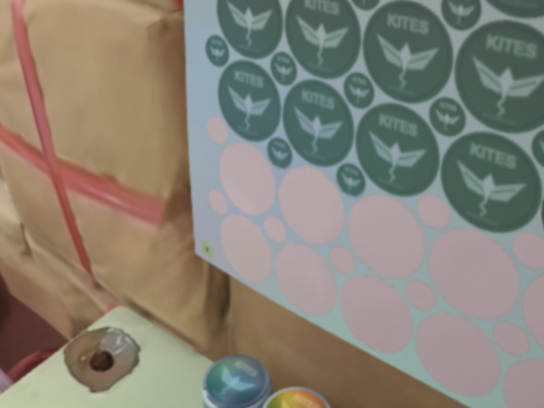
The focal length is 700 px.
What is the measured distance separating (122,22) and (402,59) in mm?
236

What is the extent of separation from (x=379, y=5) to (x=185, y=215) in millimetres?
300

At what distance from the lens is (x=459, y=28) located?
31.0 centimetres

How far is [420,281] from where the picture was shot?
38.0 centimetres

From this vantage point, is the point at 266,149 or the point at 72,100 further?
the point at 72,100

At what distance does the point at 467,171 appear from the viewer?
0.337 m

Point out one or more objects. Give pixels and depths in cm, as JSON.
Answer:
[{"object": "small blue-grey cylinder", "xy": [239, 400], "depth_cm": 55.2}]

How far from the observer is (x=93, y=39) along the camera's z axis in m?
0.519

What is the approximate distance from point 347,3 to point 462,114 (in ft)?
0.263

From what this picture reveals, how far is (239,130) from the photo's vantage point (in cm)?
43.2

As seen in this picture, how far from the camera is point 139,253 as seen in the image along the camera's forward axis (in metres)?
0.650

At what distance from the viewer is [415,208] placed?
0.366 metres

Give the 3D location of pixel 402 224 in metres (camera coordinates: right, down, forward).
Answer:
(0.069, 0.011, 0.375)

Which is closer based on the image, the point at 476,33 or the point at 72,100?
the point at 476,33

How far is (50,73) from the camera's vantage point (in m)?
0.592

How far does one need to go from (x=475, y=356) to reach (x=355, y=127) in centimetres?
13.6

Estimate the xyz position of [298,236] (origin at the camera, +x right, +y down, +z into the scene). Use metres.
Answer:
(0.016, 0.020, 0.428)

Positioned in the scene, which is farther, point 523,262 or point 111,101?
point 111,101
